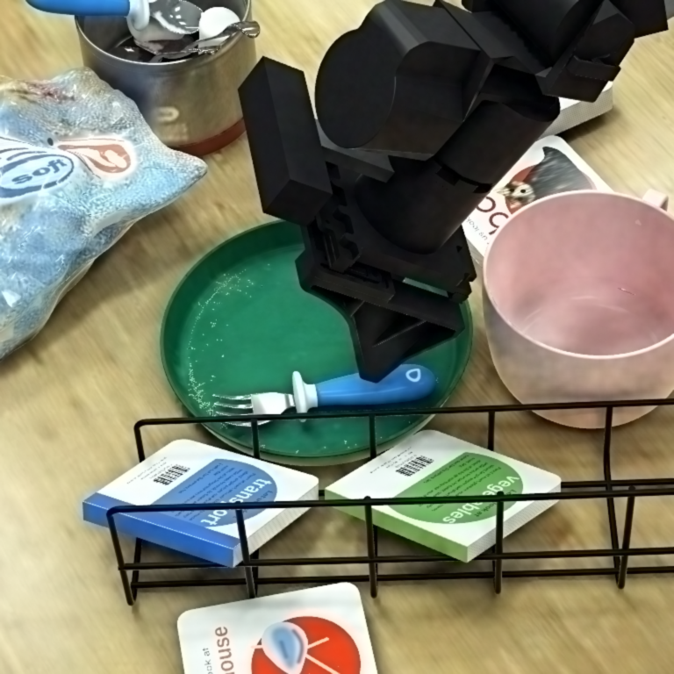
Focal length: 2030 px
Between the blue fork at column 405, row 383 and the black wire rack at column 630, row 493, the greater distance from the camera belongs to the blue fork.
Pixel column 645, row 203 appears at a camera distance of 46 inches.
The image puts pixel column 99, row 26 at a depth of 53 inches.
